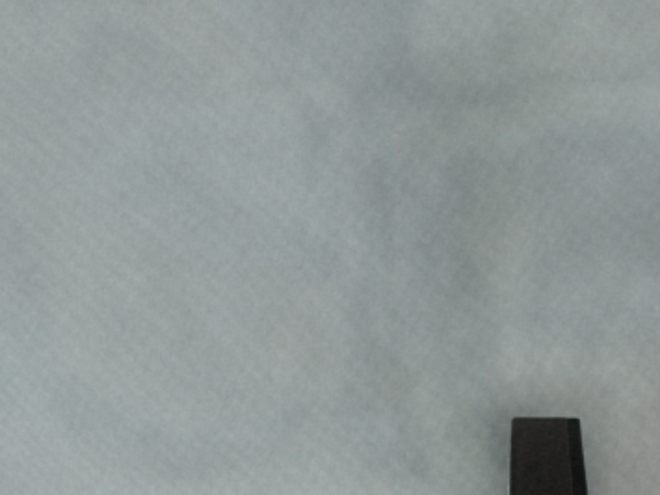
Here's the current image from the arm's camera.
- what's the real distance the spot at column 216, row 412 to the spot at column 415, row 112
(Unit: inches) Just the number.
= 1.5
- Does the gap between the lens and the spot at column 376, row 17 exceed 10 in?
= No
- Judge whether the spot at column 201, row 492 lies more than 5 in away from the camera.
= Yes
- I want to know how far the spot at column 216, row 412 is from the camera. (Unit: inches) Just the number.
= 7.0
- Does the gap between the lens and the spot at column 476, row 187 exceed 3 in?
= Yes
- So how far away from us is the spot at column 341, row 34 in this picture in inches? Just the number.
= 6.4
